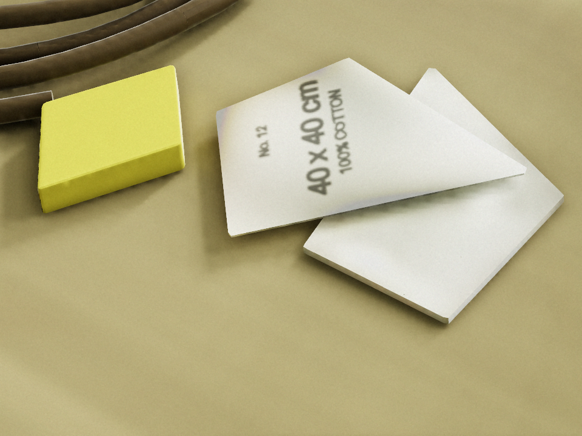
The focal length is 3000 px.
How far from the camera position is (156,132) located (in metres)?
0.701

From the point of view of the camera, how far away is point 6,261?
69.1cm

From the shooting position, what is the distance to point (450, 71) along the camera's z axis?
2.362 ft

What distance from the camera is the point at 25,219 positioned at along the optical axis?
699mm

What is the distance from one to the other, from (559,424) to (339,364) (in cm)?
5.1

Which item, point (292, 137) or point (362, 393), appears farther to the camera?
point (292, 137)

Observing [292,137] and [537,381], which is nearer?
[537,381]

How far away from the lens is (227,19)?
0.736 meters

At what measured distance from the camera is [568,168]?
69.7cm

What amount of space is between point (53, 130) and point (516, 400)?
0.429 ft

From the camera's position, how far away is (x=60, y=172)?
0.695m

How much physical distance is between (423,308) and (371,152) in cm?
4.6

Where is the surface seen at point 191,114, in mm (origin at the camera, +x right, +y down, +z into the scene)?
(-24, -25, 717)

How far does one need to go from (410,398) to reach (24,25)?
143 mm

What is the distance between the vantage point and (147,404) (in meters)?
0.662

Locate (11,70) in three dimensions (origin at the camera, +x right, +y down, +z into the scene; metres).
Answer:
(-0.066, -0.035, 0.716)

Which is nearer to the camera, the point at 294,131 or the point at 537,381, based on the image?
the point at 537,381

